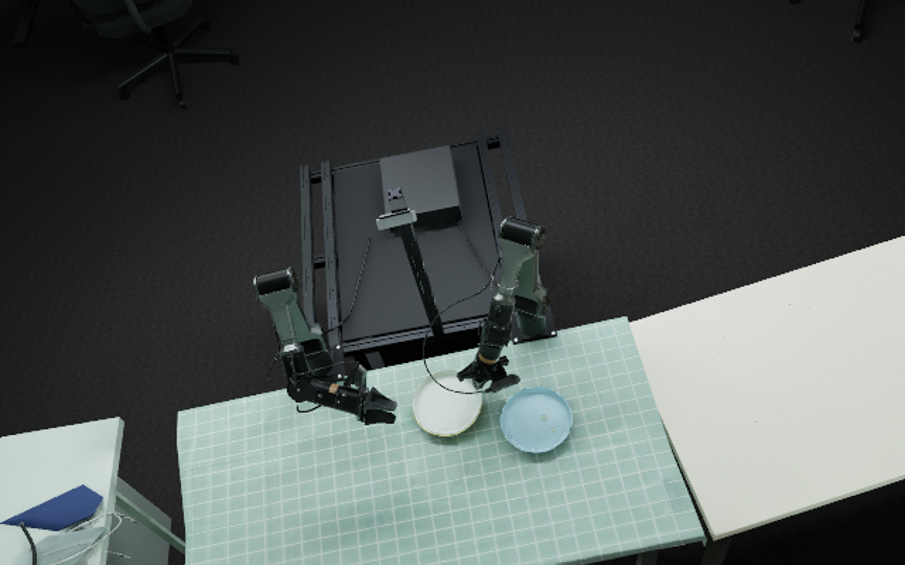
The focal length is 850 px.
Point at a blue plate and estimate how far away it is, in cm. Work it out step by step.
Position in the image: (530, 410)
Edges: (511, 444), (560, 395)
Size in pixels = √((560 − 511)² + (444 − 395)²) = 69 px
Actual size ≈ 18.0 cm
Distance from the camera = focal length × actual size / size in pixels = 850 × 18.0 / 69 = 221.7 cm
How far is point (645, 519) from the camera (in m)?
1.994
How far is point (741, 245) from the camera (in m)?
3.279
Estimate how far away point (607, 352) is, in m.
2.258
